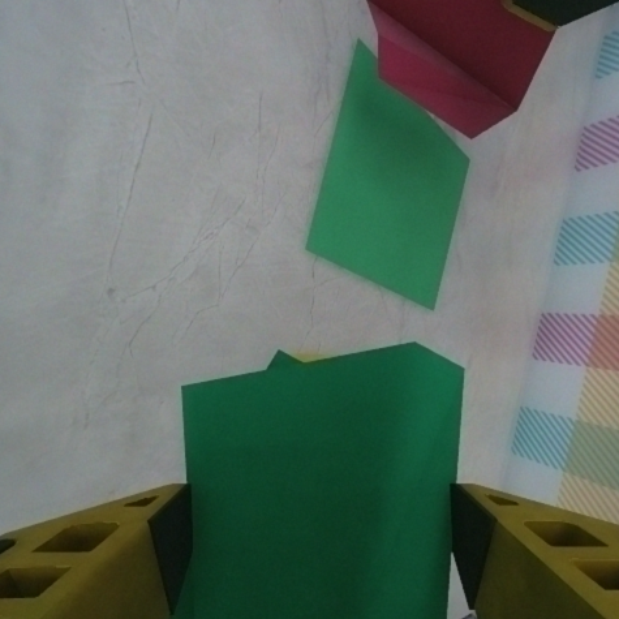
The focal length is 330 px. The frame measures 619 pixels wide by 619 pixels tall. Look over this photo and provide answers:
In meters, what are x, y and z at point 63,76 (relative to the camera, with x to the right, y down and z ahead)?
(-0.132, -0.122, 0.209)

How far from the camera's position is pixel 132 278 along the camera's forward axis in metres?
0.224

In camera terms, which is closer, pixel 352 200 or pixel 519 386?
pixel 352 200

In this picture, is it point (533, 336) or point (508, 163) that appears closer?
point (508, 163)

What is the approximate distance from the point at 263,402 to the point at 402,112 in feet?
1.168

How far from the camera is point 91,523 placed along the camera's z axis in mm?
65

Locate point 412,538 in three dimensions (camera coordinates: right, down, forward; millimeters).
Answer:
(29, 64, 82)

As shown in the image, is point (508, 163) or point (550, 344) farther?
point (550, 344)

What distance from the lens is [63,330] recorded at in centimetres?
20.4

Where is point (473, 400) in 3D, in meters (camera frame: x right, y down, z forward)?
(0.242, 0.138, 0.455)

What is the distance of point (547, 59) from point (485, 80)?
13.22 inches

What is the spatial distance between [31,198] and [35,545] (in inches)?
7.86

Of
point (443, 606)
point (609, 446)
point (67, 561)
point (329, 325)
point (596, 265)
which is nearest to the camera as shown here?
point (67, 561)

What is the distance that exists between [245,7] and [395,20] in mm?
106

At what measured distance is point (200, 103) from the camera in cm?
24.8

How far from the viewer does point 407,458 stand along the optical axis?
0.276 feet

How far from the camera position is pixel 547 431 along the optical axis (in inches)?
20.18

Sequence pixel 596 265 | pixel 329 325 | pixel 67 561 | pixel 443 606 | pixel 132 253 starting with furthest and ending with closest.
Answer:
pixel 596 265
pixel 329 325
pixel 132 253
pixel 443 606
pixel 67 561

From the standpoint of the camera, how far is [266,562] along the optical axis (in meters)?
0.082

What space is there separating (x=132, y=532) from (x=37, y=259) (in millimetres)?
193

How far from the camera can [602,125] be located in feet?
1.975

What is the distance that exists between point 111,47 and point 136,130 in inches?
1.67

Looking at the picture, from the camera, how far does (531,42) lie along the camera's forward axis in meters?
0.260
